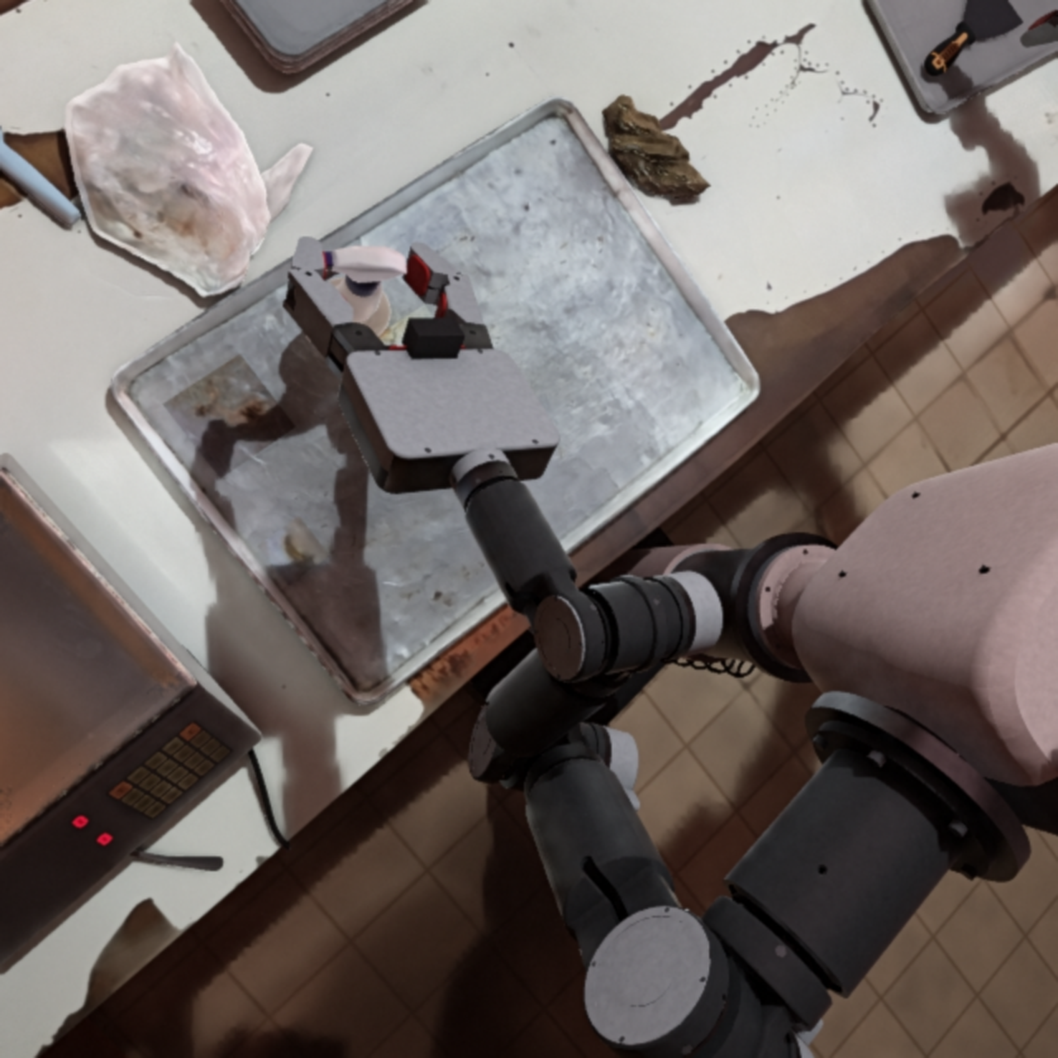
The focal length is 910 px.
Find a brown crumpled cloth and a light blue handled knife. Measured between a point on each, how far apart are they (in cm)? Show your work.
Brown crumpled cloth: at (640, 152), depth ≈ 113.5 cm
Light blue handled knife: at (14, 166), depth ≈ 93.9 cm
Offset across the image ≈ 68.1 cm
Depth offset = 113.5 − 93.9 = 19.6 cm
Straight-line distance = √(offset across the image² + depth offset²) = √(68.1² + 19.6²) = 70.9 cm
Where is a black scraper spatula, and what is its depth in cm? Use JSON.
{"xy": [982, 25], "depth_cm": 132.8}
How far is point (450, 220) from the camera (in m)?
1.084
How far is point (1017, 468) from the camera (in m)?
0.701
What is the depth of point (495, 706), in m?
0.723
